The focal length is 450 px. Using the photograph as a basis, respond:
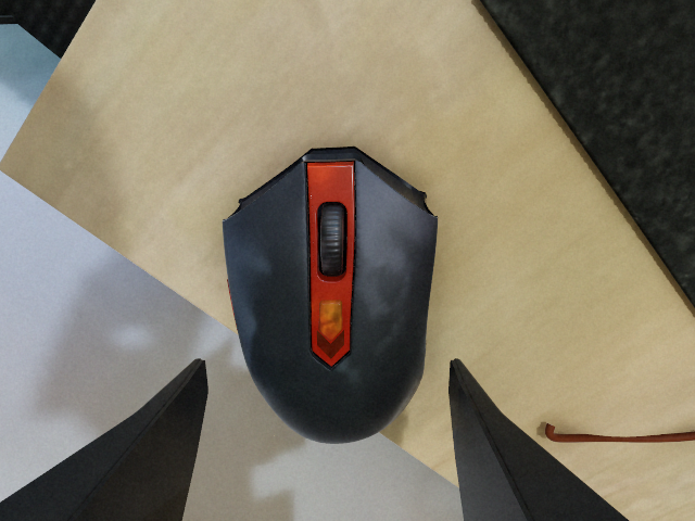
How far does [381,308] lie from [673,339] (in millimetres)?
127

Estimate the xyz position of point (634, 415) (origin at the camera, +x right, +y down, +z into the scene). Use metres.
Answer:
(0.126, 0.068, 0.192)

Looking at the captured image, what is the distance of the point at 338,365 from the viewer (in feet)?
0.437

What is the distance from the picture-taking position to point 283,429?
632 mm

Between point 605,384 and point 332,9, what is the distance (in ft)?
0.578

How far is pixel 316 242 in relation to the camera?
12.8 cm

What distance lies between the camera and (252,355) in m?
0.139

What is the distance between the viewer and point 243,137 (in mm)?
141

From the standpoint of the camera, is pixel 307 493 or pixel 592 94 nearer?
pixel 592 94

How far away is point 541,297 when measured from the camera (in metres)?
0.164

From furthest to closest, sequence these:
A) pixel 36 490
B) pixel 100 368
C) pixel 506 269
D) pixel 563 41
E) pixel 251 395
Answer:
1. pixel 251 395
2. pixel 100 368
3. pixel 506 269
4. pixel 563 41
5. pixel 36 490

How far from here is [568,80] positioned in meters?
0.125

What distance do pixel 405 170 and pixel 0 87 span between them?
785 millimetres

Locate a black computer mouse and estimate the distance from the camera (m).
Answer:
(298, 241), 0.127 m

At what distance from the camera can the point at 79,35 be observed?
129 mm

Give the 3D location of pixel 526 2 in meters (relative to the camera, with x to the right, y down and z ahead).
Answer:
(0.047, -0.068, 0.117)

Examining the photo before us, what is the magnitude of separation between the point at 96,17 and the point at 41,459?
418mm

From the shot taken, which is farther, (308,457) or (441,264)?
(308,457)
